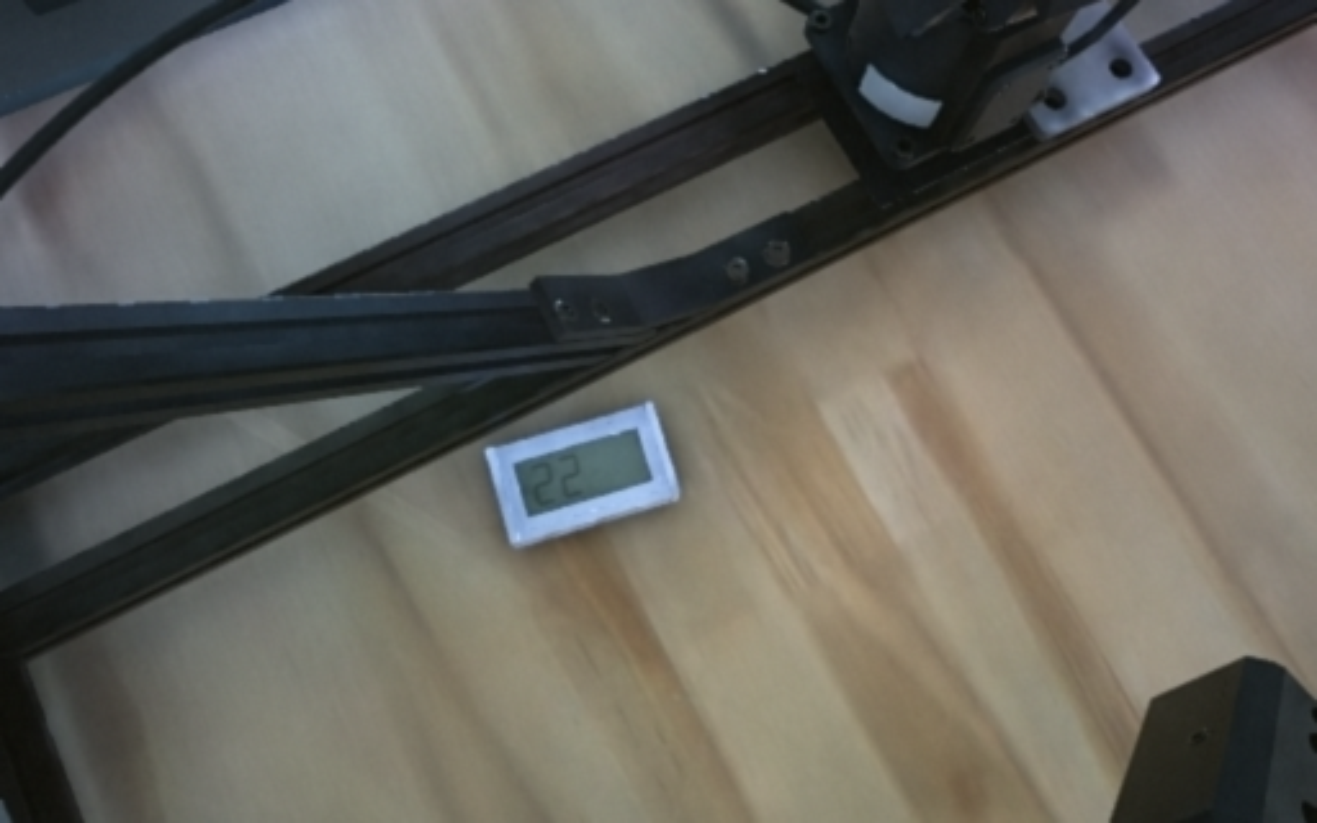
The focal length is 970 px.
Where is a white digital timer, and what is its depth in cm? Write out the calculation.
Position in the image: (603, 469)
Edges: (499, 499), (666, 451)
Size in the image = sqrt((666 - 499)**2 + (499 - 451)**2) = 174 px
Actual size ~ 5.8 cm
Depth = focal length * actual size / size in the image = 970 * 5.8 / 174 = 32.3 cm
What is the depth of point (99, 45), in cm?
134.9
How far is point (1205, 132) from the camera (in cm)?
38.3
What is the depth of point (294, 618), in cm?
32.2
